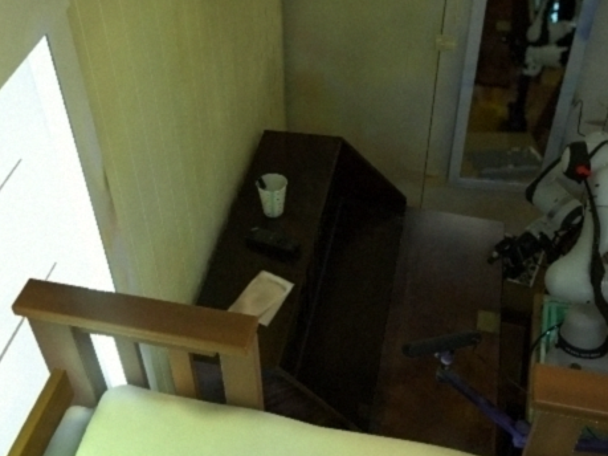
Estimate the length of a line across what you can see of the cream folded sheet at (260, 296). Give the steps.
True size ≈ 11.1 cm
Edges: (245, 287), (278, 308)
Size in pixels = sqrt((278 - 245)^2 + (308 - 287)^2) = 39 px
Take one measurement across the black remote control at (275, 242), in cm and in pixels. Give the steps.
True size ≈ 16.4 cm
Edges: (247, 233), (298, 250)
Size in pixels = sqrt((298 - 247)^2 + (250 - 233)^2) = 54 px
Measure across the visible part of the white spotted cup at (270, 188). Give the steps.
True size ≈ 12.8 cm
Edges: (267, 215), (273, 173)
Size in pixels = sqrt((273 - 267)^2 + (215 - 173)^2) = 42 px
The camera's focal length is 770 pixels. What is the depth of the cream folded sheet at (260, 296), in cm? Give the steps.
Depth = focal length * true size / size in pixels = 770 * 11.1 / 39 = 219.2 cm
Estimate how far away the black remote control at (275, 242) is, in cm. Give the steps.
Depth = focal length * true size / size in pixels = 770 * 16.4 / 54 = 233.9 cm
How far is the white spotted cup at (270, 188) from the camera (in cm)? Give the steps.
Depth = focal length * true size / size in pixels = 770 * 12.8 / 42 = 234.7 cm
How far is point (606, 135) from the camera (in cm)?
208.8
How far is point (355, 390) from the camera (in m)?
2.190
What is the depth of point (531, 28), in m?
2.585
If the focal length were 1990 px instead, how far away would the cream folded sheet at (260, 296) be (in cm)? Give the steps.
Depth = focal length * true size / size in pixels = 1990 * 11.1 / 39 = 566.4 cm
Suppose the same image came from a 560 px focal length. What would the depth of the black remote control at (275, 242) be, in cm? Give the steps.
Depth = focal length * true size / size in pixels = 560 * 16.4 / 54 = 170.1 cm
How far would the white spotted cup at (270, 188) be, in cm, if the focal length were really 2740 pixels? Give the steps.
Depth = focal length * true size / size in pixels = 2740 * 12.8 / 42 = 835.0 cm
